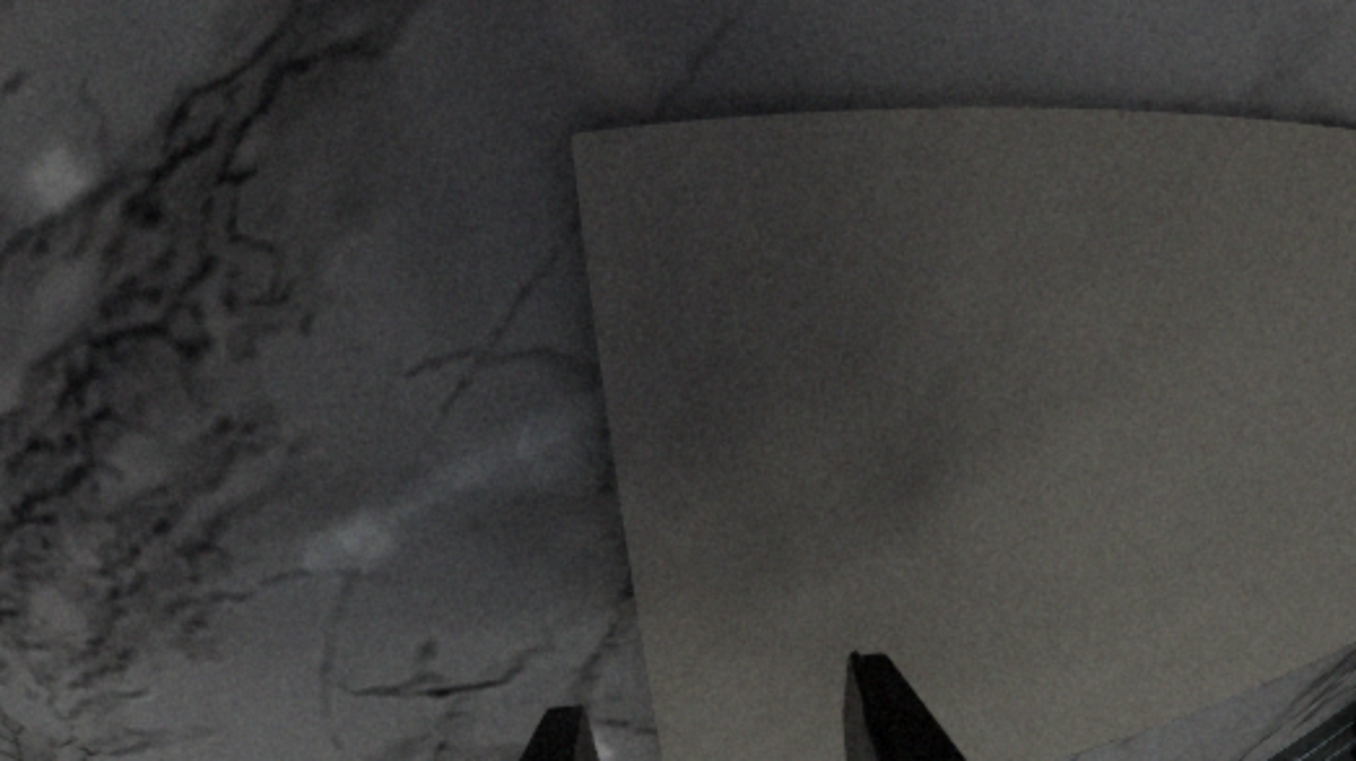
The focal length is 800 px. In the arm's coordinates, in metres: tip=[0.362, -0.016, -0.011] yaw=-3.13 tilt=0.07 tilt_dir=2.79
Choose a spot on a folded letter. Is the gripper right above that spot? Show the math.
Folded letter: at (1040, 453)
Going straight down, the gripper lands at: (678, 619)
Error right in the picture ≈ 0.052 m
Error up in the picture ≈ 0.020 m
Picture right, in the arm's axes = (cos(yaw), sin(yaw)) = (cos(-3.13), sin(-3.13)) = (-1.000, -0.012)
Picture up, in the arm's axes = (-sin(yaw), cos(yaw)) = (0.012, -1.000)
Move = error right × picture right + error up × picture up = 0.052 × (-1.000, -0.012) + 0.020 × (0.012, -1.000) = (-0.052, -0.021) m
Goal = tip + move = (0.362, -0.016) + (-0.052, -0.021) = (0.310, -0.037) m
Length of the move = √((-0.052)² + (-0.021)²) = 0.056 m
Lined up (within 0.02 m)? 0.056 ≥ 0.02, so no
